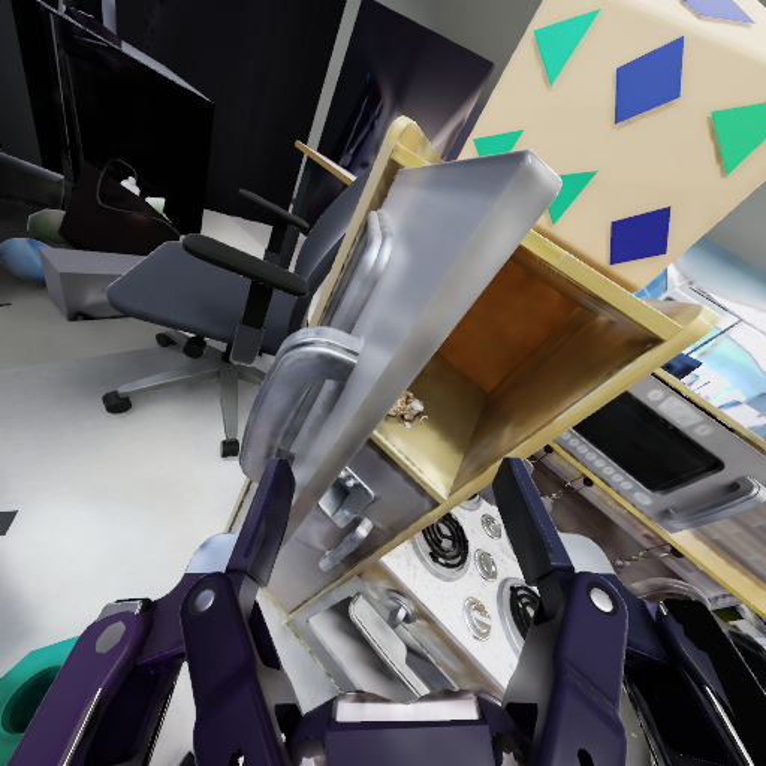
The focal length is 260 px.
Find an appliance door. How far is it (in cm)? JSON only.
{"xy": [334, 362], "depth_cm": 9.7}
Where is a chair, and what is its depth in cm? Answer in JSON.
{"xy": [220, 310], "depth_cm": 76.0}
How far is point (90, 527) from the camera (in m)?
0.662
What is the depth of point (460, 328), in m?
0.610
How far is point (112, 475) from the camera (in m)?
0.756
